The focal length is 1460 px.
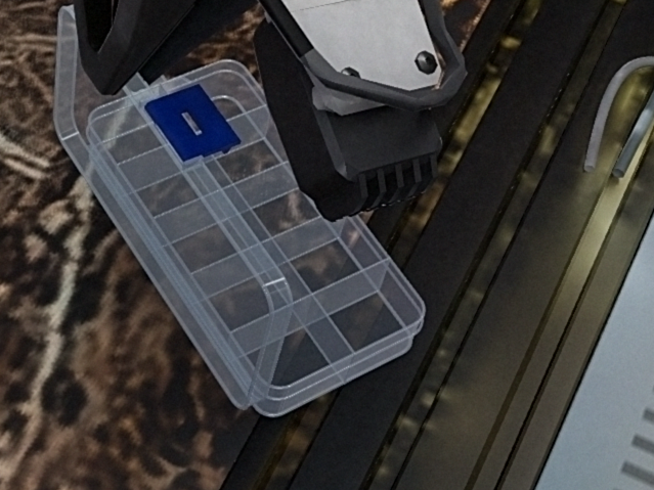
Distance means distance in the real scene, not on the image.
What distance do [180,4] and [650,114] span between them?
227 millimetres

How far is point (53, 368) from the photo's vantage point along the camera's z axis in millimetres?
478

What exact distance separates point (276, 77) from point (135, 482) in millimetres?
166

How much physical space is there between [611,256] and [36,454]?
0.685 ft

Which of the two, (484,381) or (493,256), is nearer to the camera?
(484,381)

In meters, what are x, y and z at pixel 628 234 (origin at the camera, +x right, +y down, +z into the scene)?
(0.107, -0.004, 0.520)

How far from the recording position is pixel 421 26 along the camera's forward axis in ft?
1.162

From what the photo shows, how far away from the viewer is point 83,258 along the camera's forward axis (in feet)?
1.643

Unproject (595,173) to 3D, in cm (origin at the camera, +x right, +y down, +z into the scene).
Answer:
(9.8, -2.6, 53.4)

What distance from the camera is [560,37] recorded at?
56.8cm

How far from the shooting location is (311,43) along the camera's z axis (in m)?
0.326

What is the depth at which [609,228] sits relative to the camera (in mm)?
532

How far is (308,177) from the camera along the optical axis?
0.348 meters

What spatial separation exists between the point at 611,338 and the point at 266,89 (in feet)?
0.630

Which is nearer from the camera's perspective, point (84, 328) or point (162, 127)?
point (162, 127)

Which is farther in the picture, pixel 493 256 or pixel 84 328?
pixel 493 256

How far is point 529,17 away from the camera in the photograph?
58.4 cm

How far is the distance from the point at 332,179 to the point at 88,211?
18.9 centimetres

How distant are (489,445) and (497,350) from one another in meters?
0.032

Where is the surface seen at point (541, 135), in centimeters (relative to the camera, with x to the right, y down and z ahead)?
(8.1, -4.1, 55.2)

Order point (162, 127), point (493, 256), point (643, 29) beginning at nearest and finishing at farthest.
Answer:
1. point (162, 127)
2. point (493, 256)
3. point (643, 29)

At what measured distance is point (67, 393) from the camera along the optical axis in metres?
0.473

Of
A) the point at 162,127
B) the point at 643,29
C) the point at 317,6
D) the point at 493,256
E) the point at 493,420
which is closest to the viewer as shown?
the point at 317,6
